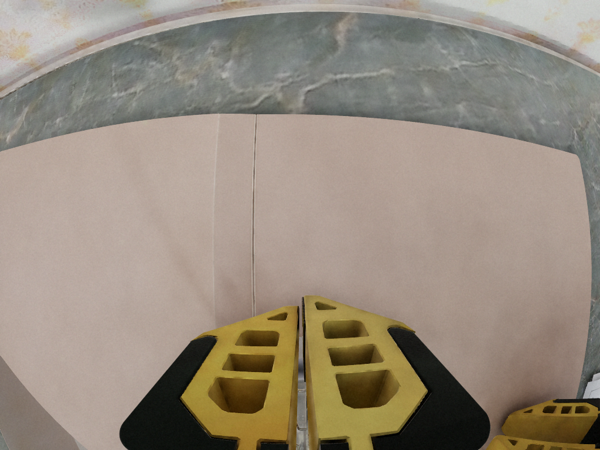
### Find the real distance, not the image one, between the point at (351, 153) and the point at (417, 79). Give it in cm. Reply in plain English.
Measured point to point, the point at (351, 153) and the point at (417, 79) are 7.5 centimetres apart.

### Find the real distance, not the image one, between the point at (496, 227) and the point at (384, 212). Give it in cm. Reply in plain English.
Measured point to point, the point at (496, 227) and the point at (384, 212) are 7.0 centimetres apart.

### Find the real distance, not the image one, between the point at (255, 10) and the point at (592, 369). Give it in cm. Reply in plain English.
Measured point to point, the point at (255, 10) and the point at (592, 369) are 40.1 centimetres apart.

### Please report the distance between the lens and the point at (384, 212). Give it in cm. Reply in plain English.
The picture puts the point at (384, 212) at a depth of 13.1 centimetres.

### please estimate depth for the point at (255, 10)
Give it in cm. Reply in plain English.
The distance from the camera to the point at (255, 10) is 17.8 centimetres.

